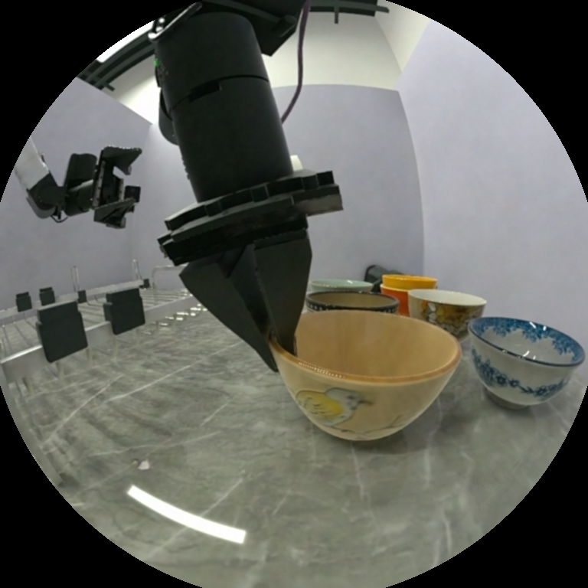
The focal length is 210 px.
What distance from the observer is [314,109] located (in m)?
0.579

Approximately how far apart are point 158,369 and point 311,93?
0.966m

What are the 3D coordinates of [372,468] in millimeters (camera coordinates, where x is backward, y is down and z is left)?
(-81, 93, -42)

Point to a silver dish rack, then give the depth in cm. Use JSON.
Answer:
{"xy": [60, 337], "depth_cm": 5.9}

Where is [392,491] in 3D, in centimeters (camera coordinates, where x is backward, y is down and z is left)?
(-6.3, 9.6, -4.8)

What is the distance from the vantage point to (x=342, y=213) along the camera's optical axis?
634 millimetres

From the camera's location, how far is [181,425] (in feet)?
0.359

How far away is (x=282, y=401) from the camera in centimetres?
14.7

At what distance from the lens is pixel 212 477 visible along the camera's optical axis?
7.4cm

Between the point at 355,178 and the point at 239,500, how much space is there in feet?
2.495

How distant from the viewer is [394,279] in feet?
1.109

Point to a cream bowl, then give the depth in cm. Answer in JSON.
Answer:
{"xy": [368, 362], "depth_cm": 15.7}

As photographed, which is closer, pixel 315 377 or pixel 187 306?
pixel 315 377

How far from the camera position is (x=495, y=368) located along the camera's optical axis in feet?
0.292

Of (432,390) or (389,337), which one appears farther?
(389,337)

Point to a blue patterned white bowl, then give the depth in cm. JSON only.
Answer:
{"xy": [509, 373], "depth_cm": 7.7}

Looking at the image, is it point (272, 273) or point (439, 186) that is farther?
point (439, 186)

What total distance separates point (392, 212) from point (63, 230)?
112.6cm

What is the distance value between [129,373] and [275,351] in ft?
0.587

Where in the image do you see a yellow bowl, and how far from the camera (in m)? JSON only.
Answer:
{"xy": [428, 284], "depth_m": 0.312}

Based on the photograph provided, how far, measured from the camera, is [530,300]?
20.4 cm
